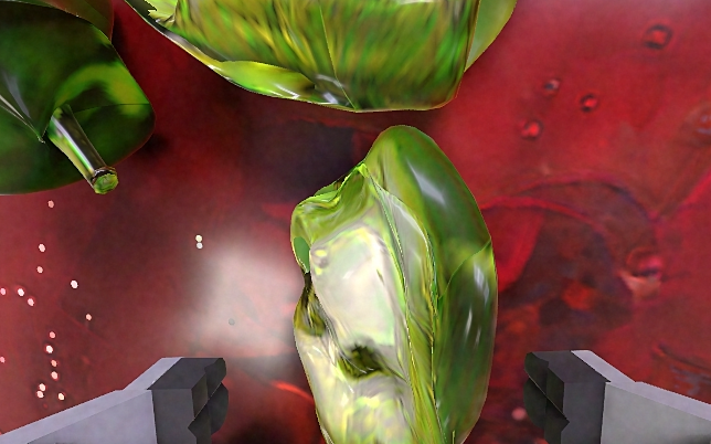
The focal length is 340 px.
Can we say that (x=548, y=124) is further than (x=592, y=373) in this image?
Yes

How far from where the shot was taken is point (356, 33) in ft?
0.28

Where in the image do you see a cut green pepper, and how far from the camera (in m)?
(426, 272), 0.078 m

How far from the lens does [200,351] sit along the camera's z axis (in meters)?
0.16

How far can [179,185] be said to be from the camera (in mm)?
153

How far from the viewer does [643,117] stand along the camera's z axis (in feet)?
0.36

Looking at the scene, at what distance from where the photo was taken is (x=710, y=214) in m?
0.11

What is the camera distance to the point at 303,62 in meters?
0.10

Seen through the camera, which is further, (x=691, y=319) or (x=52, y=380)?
(x=52, y=380)

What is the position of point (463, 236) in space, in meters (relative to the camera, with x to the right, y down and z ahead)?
(0.024, 0.004, 0.077)

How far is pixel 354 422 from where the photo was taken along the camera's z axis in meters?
0.11

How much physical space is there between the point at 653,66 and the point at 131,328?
234mm

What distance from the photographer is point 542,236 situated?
0.393ft

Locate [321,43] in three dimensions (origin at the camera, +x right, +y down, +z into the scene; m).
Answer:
(-0.008, -0.046, 0.092)

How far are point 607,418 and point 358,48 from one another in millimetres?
99

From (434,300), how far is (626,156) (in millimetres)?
88

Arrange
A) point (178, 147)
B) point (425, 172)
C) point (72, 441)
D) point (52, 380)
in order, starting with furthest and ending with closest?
point (52, 380) > point (178, 147) > point (425, 172) > point (72, 441)

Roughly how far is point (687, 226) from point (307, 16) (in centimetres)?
13.2
